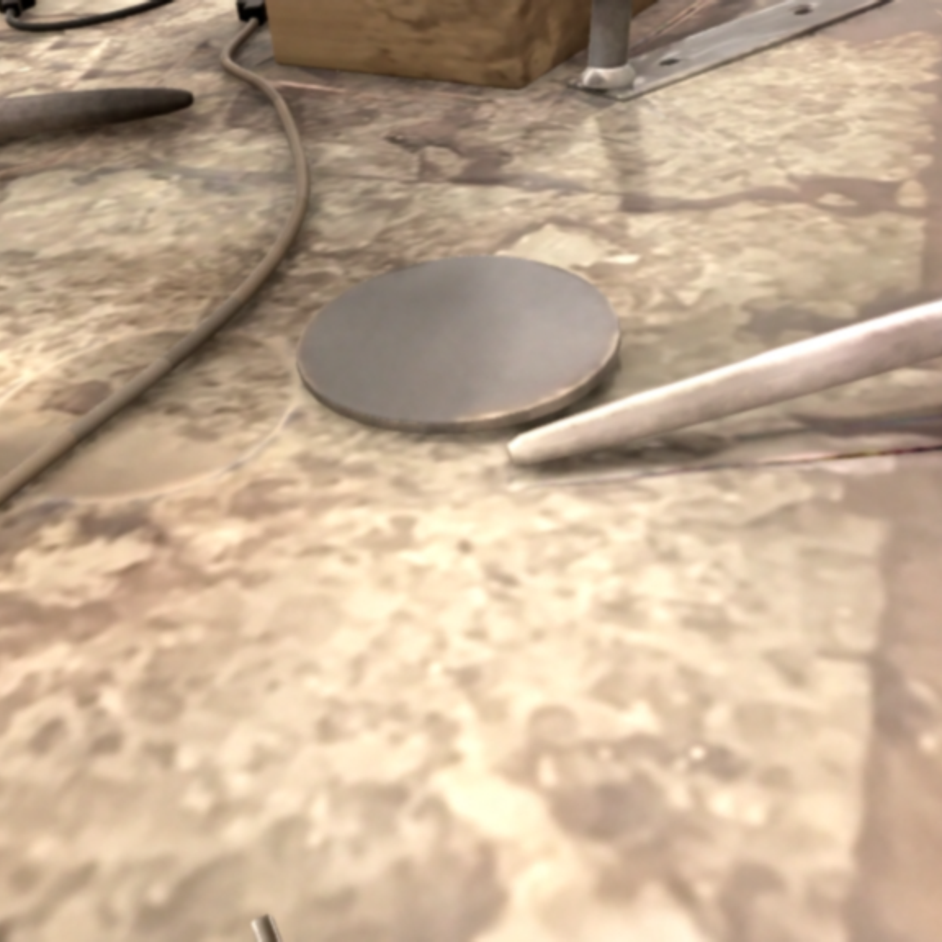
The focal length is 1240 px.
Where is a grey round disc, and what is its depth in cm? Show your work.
Pixel: (396, 337)
Opposite edges: (296, 356), (619, 333)
Apparent span = √((619 - 296)² + (356 - 333)²) = 324 px
Real span ≈ 11.4 cm
Depth = focal length · real span / apparent span = 1240 · 11.4 / 324 = 43.6 cm
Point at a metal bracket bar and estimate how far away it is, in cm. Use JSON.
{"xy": [764, 31], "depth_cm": 68.6}
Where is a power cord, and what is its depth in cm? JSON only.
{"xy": [20, 5], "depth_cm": 99.1}
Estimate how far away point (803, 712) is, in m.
0.285
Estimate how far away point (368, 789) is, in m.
0.284
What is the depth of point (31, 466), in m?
0.409
